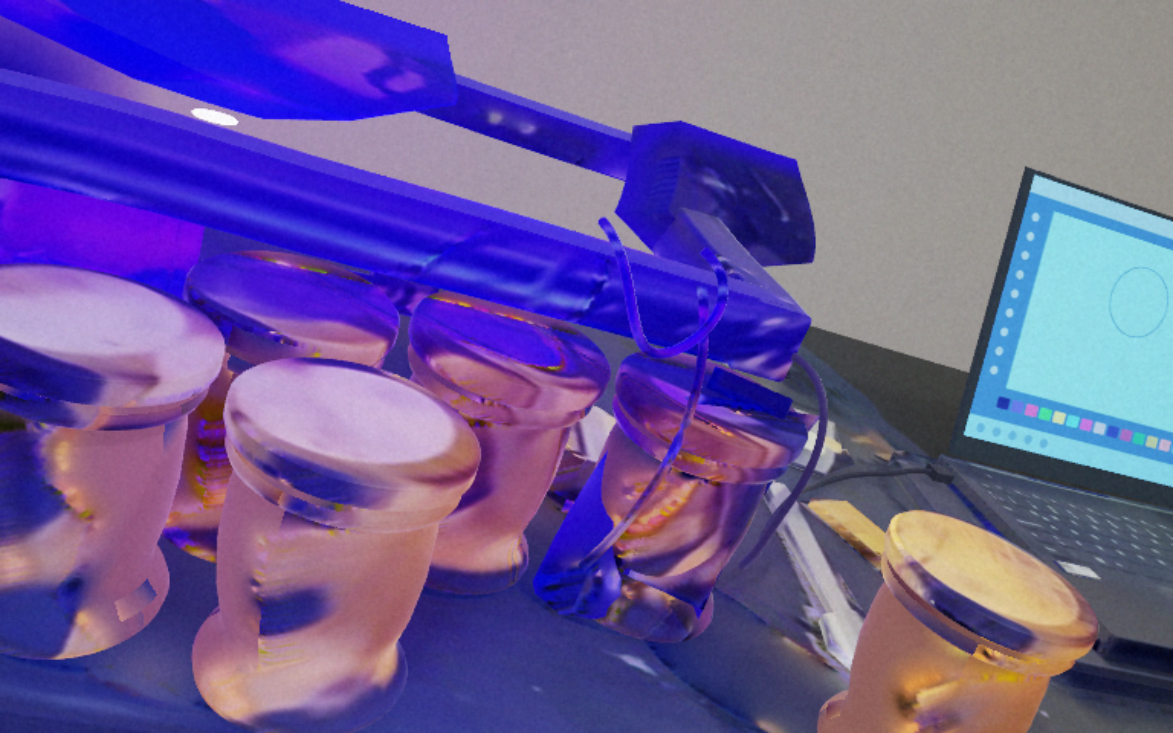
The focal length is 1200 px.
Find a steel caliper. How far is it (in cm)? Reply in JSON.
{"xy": [836, 625], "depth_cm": 62.2}
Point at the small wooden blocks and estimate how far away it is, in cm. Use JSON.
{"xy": [863, 527], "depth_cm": 74.9}
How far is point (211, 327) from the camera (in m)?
0.449
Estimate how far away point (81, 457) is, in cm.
39.9
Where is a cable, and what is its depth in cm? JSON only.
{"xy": [776, 518], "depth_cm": 57.6}
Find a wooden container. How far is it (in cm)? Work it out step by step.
Position in the image: (744, 455)
Endpoints: (633, 636), (754, 411)
Size in the image = √((754 - 633)² + (636 - 411)²) = 255 px
Real size ≈ 11.8 cm
Depth = focal length · real size / size in the image = 1200 · 11.8 / 255 = 55.5 cm
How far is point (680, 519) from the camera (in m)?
0.537
